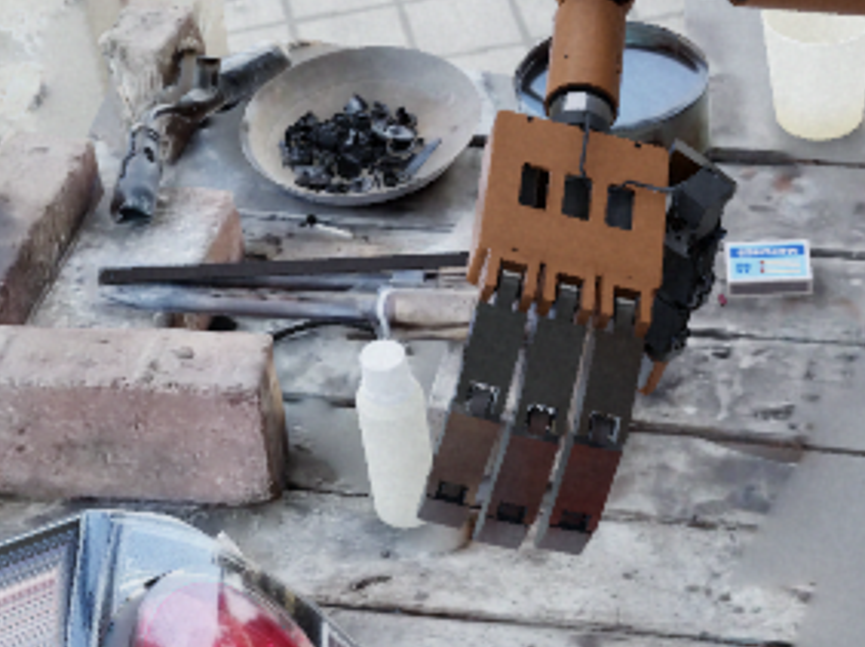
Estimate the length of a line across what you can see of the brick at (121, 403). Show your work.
Real span: about 13.0 cm
Edges: (119, 505), (123, 328)
Span in the image = sqrt((123 - 119)^2 + (505 - 328)^2) = 177 px
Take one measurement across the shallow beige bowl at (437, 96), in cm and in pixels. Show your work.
Real span: about 20.3 cm
Edges: (239, 125), (477, 125)
Span in the image = 477 - 239 = 238 px
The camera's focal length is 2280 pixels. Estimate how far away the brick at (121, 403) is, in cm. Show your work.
Depth = focal length * real span / span in the image = 2280 * 13.0 / 177 = 167.5 cm
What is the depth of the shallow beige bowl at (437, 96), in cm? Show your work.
Depth = focal length * real span / span in the image = 2280 * 20.3 / 238 = 194.5 cm
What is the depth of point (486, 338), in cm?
137.4
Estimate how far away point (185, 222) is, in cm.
179.8
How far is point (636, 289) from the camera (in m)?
1.40
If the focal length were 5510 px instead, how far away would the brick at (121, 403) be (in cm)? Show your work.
Depth = focal length * real span / span in the image = 5510 * 13.0 / 177 = 404.7 cm
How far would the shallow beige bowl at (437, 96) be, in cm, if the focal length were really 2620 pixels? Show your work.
Depth = focal length * real span / span in the image = 2620 * 20.3 / 238 = 223.5 cm
